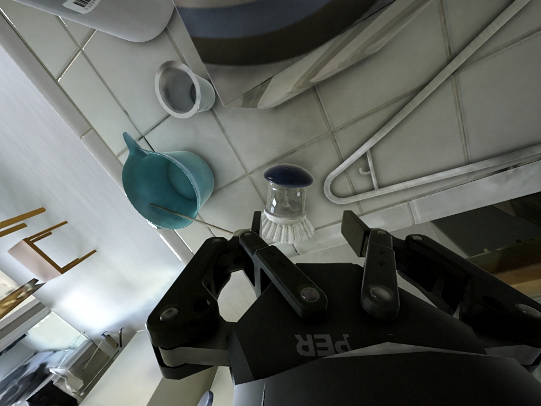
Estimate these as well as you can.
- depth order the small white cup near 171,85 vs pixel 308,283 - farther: The small white cup near 171,85
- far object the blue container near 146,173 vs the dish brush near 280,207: The blue container
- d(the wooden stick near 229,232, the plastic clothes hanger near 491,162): 10.7 in
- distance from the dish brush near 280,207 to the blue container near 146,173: 7.0 in
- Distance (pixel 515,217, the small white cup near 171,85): 32.4 in
